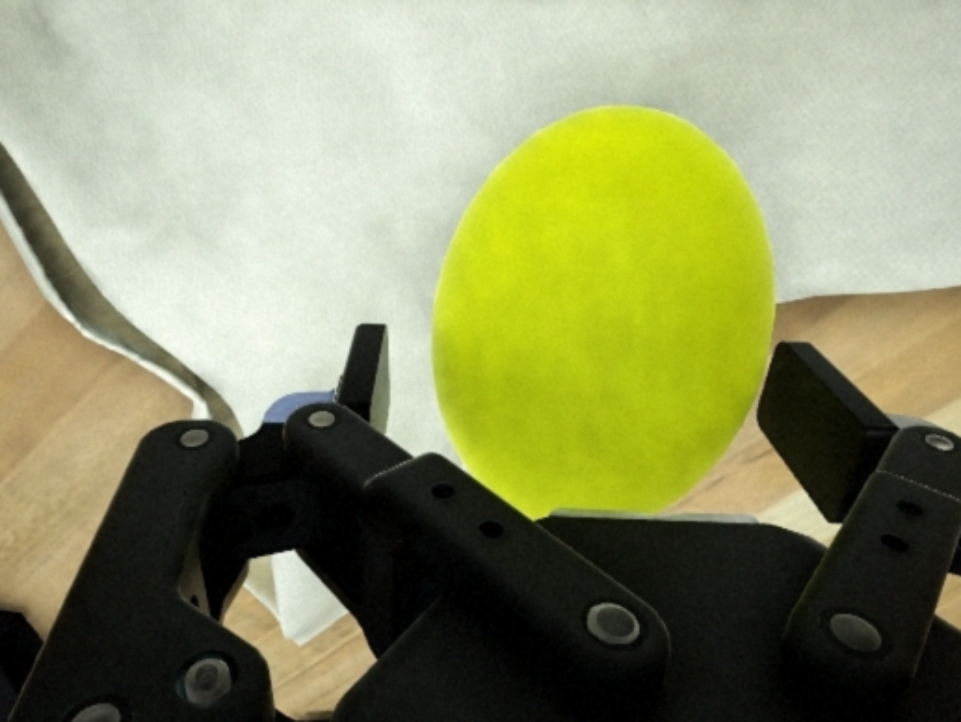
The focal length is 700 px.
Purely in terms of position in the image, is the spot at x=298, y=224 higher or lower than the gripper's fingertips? higher
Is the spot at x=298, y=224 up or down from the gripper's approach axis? up
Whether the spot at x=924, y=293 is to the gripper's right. yes
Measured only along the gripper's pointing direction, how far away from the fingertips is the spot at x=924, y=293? 3.4 cm
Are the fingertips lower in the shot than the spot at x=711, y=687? no
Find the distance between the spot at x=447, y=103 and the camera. 17.0 cm
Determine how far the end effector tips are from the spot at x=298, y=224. 7.7 cm
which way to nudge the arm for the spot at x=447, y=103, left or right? left
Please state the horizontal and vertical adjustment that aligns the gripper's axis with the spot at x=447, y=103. left by 2.9 cm, up by 5.1 cm
